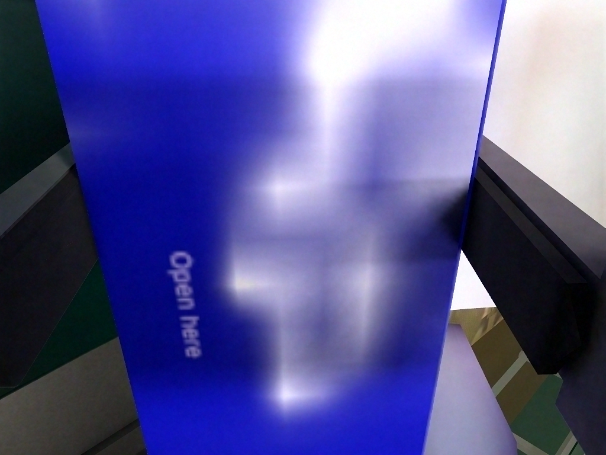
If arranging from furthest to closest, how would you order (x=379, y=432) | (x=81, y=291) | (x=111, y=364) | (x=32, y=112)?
(x=111, y=364) > (x=81, y=291) > (x=32, y=112) > (x=379, y=432)

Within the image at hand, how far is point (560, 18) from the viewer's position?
0.13 meters

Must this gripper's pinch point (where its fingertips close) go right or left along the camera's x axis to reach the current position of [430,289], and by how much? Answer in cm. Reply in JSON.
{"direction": "right", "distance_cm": 2.4}

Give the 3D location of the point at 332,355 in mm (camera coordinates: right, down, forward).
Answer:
(5, 22, 83)

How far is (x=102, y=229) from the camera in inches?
2.74

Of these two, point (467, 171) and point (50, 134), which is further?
point (50, 134)

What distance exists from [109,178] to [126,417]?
764mm

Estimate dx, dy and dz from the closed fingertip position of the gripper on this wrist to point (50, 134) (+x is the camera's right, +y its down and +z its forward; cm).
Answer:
(-10.5, -2.9, 12.1)

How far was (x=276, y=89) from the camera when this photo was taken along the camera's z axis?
0.199ft

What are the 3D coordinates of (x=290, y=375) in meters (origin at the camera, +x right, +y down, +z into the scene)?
(-0.002, 0.026, 0.085)

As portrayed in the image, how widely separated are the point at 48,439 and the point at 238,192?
72.9cm

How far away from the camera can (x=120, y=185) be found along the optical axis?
0.218 feet

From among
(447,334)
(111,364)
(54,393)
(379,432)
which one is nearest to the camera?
(379,432)

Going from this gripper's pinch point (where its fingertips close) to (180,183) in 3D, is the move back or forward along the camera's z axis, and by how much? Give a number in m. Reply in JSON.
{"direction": "back", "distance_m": 0.021}

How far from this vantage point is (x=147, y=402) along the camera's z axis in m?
0.09

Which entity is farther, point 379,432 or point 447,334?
point 447,334

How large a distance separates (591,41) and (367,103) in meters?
0.10

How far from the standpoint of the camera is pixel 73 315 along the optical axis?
0.796ft

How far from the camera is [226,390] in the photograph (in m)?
0.09

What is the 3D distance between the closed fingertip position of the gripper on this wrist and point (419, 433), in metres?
0.06

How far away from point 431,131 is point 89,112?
0.04 metres

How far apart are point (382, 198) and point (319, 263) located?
0.01 metres

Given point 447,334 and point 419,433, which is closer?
point 419,433

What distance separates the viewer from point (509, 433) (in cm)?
13.3

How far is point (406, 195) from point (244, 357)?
3.9 cm

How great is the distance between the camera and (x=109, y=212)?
0.07 m

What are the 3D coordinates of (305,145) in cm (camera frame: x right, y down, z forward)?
(0.0, -1.1, 6.4)
